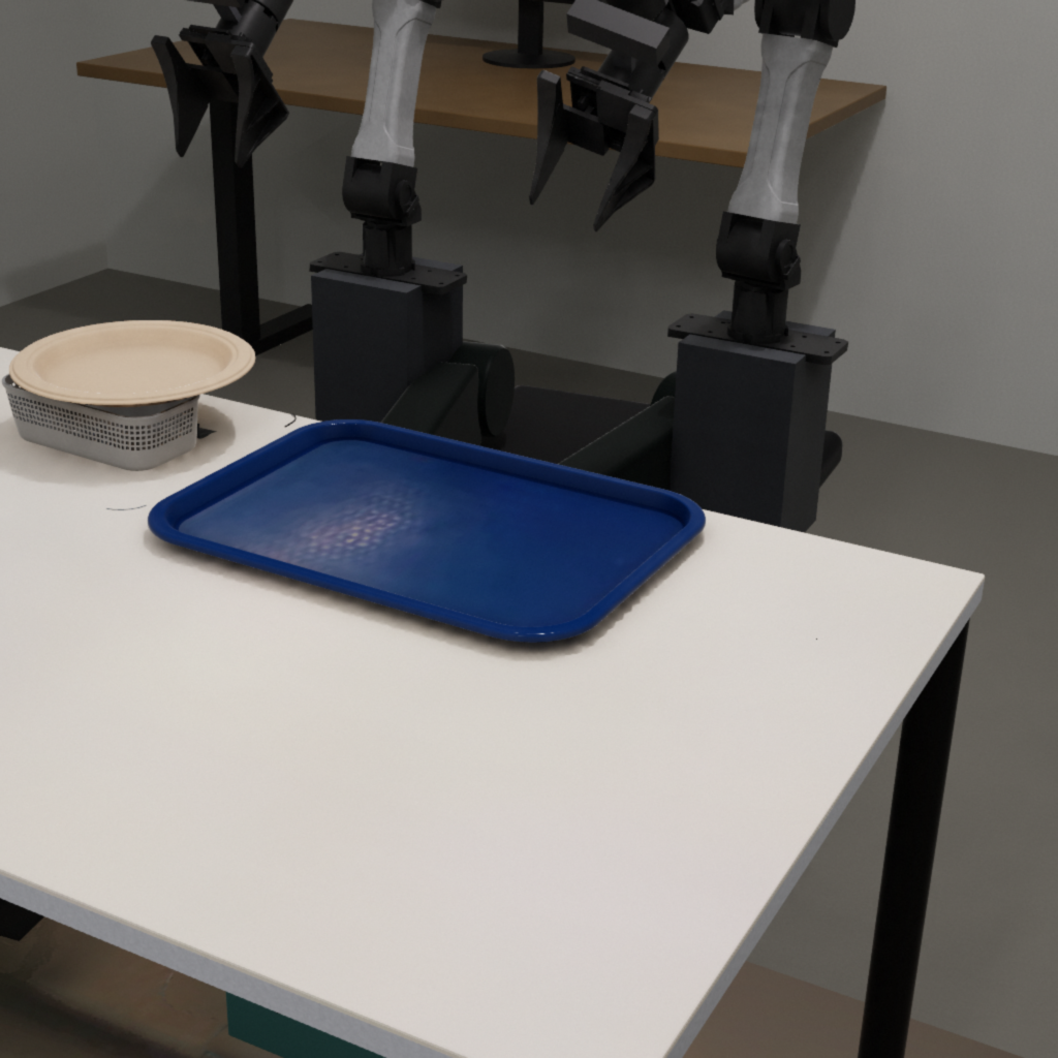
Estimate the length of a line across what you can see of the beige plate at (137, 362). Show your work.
Actual size ≈ 22.4 cm
Edge pixels: (10, 363), (253, 363)
Apparent size = 253 − 10 = 243 px
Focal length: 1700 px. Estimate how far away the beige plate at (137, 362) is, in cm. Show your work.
Depth = focal length × actual size / apparent size = 1700 × 22.4 / 243 = 156.7 cm
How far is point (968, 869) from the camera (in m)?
2.275
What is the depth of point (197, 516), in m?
1.461
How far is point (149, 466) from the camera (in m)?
1.551
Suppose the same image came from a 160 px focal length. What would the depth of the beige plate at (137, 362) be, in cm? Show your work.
Depth = focal length × actual size / apparent size = 160 × 22.4 / 243 = 14.7 cm
